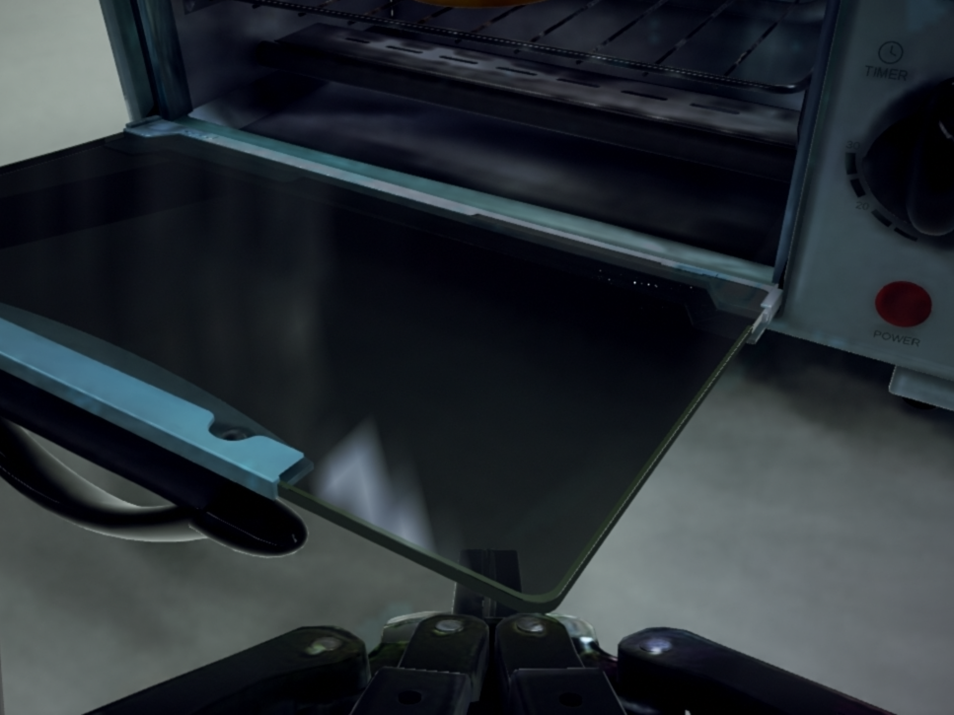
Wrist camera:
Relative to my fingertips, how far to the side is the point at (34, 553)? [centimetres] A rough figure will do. Left by 12 centimetres.
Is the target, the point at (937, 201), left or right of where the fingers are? Right.
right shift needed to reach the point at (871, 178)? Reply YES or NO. YES.
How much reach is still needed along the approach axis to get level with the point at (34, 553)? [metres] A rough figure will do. 0.05 metres.
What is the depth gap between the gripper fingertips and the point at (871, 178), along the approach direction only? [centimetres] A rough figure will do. 5 centimetres.
